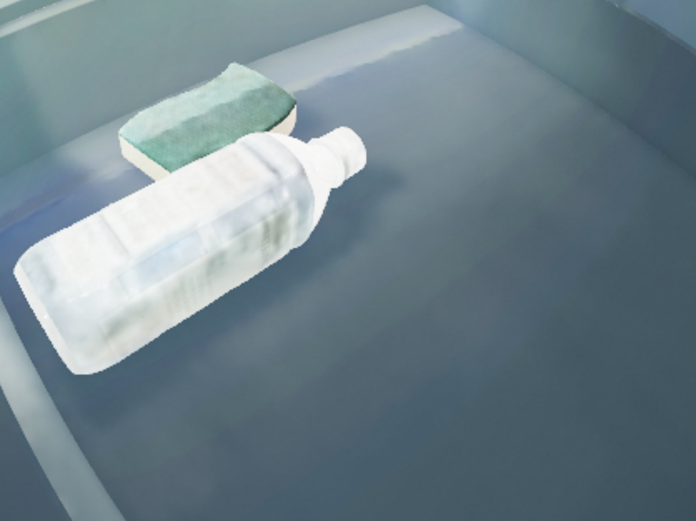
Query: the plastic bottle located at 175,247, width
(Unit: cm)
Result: 6.5 cm
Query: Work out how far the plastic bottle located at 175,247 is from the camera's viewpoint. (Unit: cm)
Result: 22.5 cm
